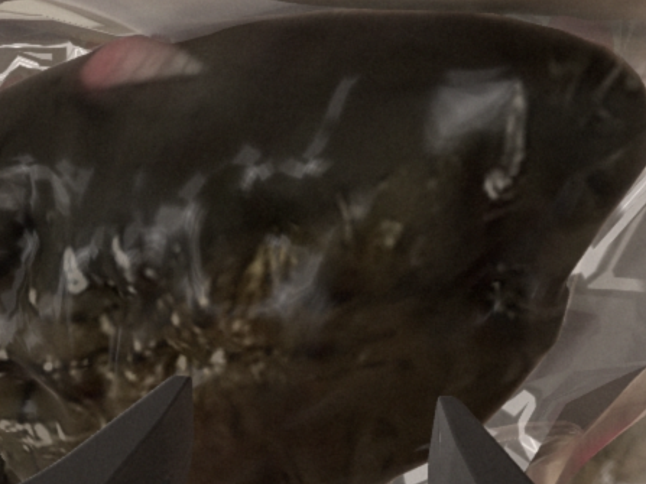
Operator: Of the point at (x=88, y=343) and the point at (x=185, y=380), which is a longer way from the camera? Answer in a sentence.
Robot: Of the pair the point at (x=88, y=343) and the point at (x=185, y=380), the one farther out is the point at (x=88, y=343).
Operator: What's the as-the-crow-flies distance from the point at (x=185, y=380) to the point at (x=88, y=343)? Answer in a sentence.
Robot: Going straight from the point at (x=185, y=380) to the point at (x=88, y=343) covers 9.5 cm.
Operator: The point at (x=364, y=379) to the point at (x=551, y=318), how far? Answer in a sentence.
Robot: Going straight from the point at (x=364, y=379) to the point at (x=551, y=318) covers 4.8 cm.
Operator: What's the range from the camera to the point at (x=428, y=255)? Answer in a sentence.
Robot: The point at (x=428, y=255) has a depth from the camera of 18.1 cm.
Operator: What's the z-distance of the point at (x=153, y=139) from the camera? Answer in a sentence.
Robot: In camera coordinates, the point at (x=153, y=139) has a depth of 19.8 cm.
